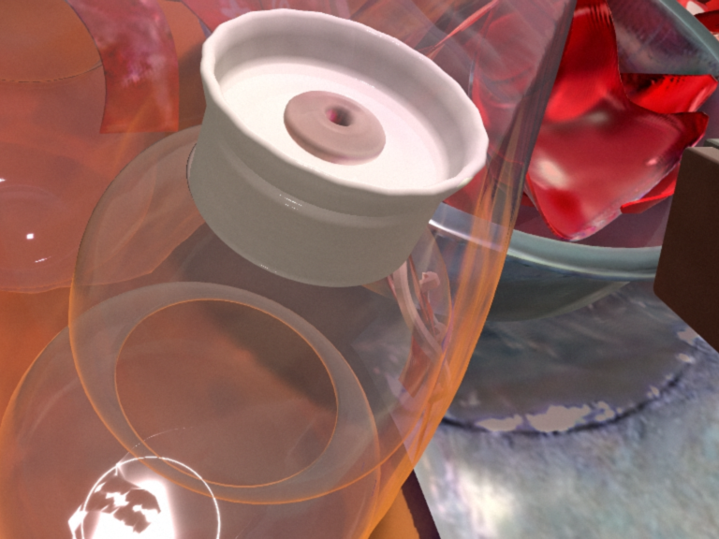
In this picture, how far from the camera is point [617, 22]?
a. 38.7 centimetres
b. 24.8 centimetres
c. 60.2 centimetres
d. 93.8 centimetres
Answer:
a.
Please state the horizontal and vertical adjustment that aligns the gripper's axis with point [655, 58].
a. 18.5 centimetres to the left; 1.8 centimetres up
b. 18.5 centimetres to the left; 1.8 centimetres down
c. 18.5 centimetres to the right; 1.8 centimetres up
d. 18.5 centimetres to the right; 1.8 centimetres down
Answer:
d.
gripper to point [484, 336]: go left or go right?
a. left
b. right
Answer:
b.
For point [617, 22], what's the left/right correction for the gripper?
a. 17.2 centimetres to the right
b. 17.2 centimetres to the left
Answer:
a.
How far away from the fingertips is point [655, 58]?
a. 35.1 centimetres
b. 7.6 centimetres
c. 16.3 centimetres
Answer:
a.
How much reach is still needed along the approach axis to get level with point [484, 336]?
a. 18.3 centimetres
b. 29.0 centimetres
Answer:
a.
